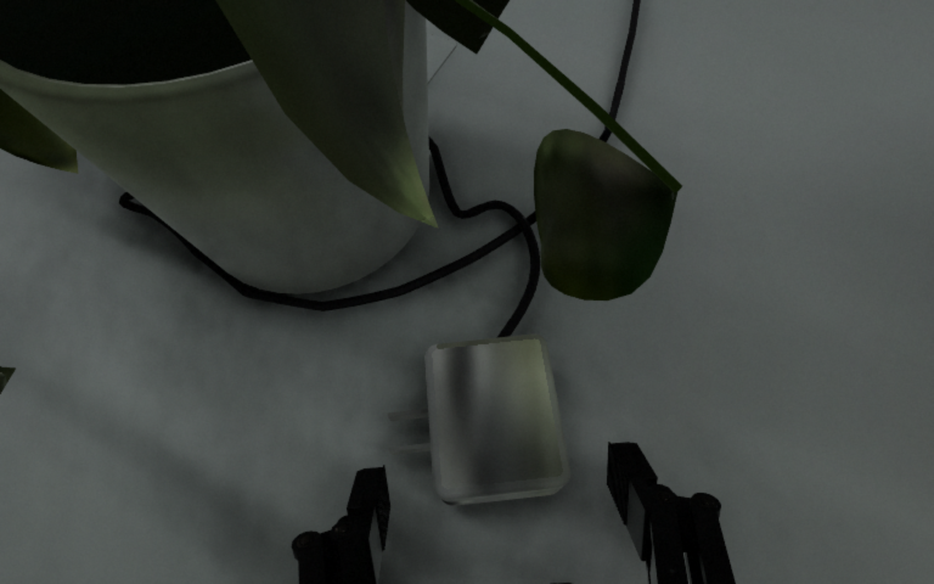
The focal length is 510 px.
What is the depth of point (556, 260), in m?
0.146
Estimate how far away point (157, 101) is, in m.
0.119
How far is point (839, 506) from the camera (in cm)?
18.6
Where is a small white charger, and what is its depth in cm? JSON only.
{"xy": [518, 428], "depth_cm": 17.2}
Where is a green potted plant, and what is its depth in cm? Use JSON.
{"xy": [342, 166], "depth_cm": 3.9}
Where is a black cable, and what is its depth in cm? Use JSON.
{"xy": [434, 150], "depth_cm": 25.5}
